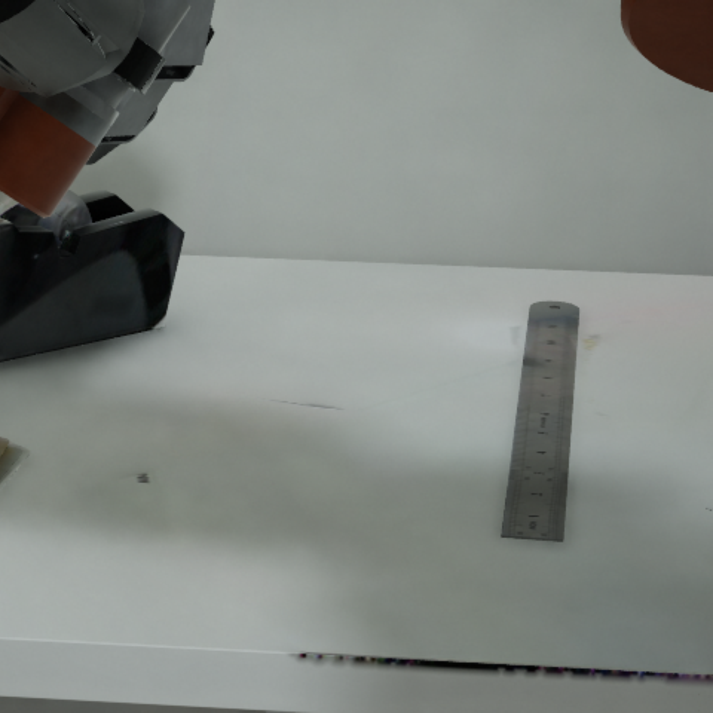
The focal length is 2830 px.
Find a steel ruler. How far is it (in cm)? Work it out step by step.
Position in the image: (550, 468)
Edges: (515, 418), (571, 422)
Span in the image = √((571 − 515)² + (422 − 418)²) = 56 px
Real span ≈ 2.6 cm
Distance from the camera = focal length × real span ÷ span in the image = 2830 × 2.6 ÷ 56 = 131.4 cm
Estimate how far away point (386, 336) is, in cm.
142.5
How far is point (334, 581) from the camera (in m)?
1.130
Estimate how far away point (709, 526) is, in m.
1.190
